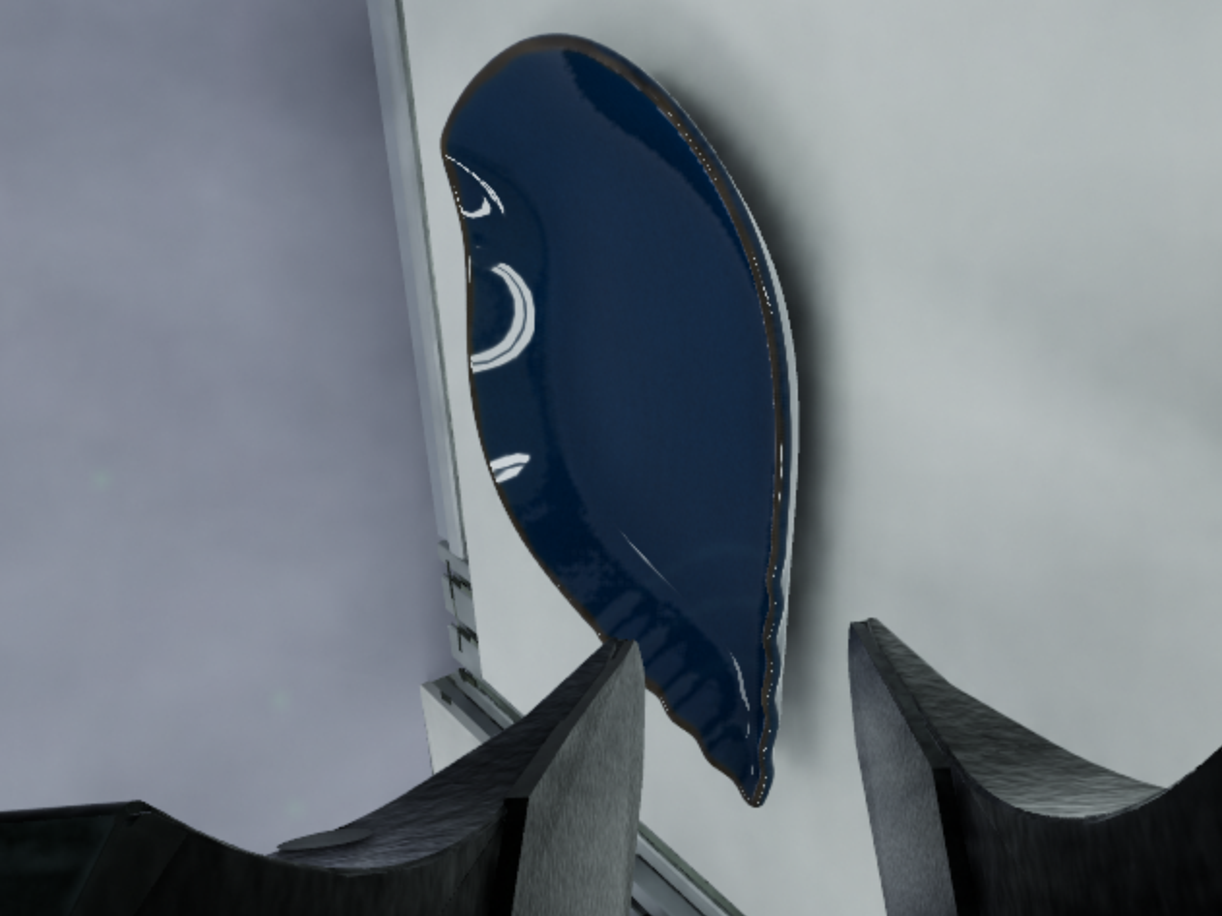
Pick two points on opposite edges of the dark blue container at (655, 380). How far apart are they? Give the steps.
Actual span ≈ 18.7 cm
Opposite edges: (591, 38), (675, 723)
Apparent span = √((675 − 591)² + (723 − 38)²) = 690 px
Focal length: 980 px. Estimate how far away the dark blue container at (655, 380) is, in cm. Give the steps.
Distance = focal length × actual span / apparent span = 980 × 18.7 / 690 = 26.6 cm
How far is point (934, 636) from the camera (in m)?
0.25
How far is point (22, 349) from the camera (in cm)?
37.0
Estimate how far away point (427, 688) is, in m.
0.54
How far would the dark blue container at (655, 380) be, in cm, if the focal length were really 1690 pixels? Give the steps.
Distance = focal length × actual span / apparent span = 1690 × 18.7 / 690 = 45.8 cm
